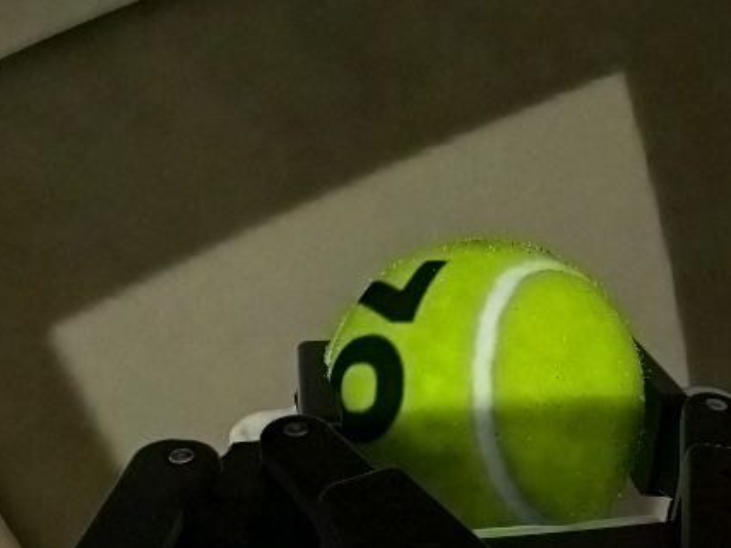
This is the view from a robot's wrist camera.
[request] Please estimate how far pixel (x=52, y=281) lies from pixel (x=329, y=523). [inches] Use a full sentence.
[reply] The straight-line distance between pixel (x=52, y=281) and pixel (x=329, y=523) is 5.2 in.
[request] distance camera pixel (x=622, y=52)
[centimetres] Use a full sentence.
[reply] Looking through the camera, pixel (x=622, y=52) is about 27.2 cm away.
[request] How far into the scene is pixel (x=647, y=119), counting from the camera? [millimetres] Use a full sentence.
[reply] The z-distance from the camera to pixel (x=647, y=119) is 282 mm.
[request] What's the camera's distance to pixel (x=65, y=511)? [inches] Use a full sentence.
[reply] Along the camera's viewing axis, pixel (x=65, y=511) is 8.1 in out.
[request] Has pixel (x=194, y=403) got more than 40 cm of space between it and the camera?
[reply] no
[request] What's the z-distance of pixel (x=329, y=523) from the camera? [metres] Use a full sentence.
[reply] Pixel (x=329, y=523) has a depth from the camera of 0.096 m.
